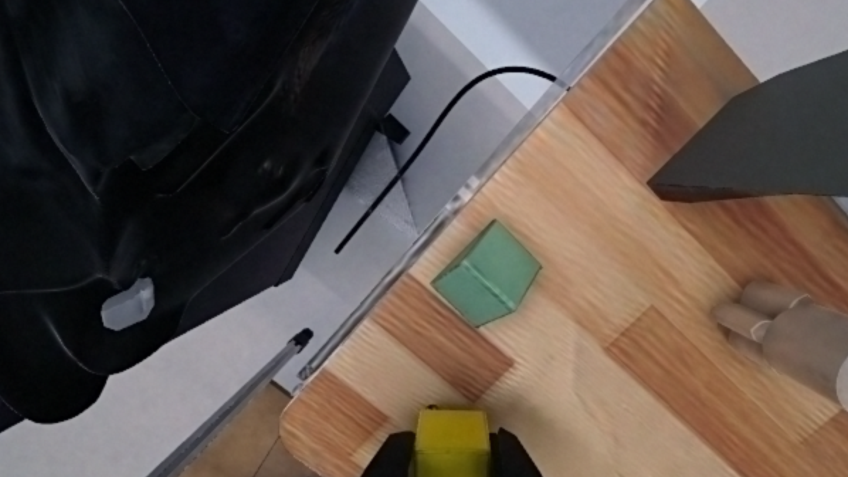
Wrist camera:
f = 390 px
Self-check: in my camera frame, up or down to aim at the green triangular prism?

up

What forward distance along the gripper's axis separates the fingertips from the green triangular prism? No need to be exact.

~0.01 meters

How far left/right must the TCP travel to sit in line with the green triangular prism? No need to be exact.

0.02 meters to the right

